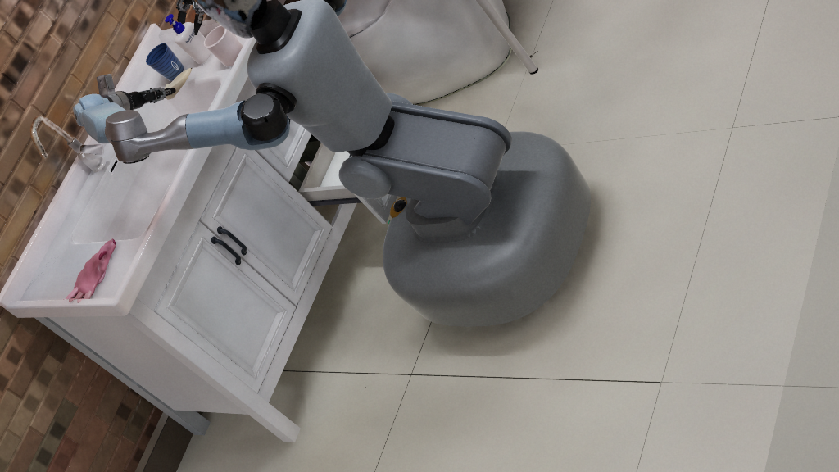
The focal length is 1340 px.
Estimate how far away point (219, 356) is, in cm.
371.8
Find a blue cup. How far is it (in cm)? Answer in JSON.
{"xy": [165, 59], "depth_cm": 392.2}
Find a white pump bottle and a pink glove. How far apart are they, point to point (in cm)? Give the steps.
White pump bottle: at (192, 43), depth: about 389.3 cm
Pink glove: at (95, 274), depth: about 355.2 cm
Gap in the image plane: about 69.4 cm
Depth gap = 389.3 - 355.2 = 34.1 cm
Total distance = sqrt(gap in the image plane^2 + depth gap^2) = sqrt(69.4^2 + 34.1^2) = 77.3 cm
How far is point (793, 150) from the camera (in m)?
3.524
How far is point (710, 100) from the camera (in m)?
3.803
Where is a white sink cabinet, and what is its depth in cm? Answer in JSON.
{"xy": [124, 201], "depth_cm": 392.4}
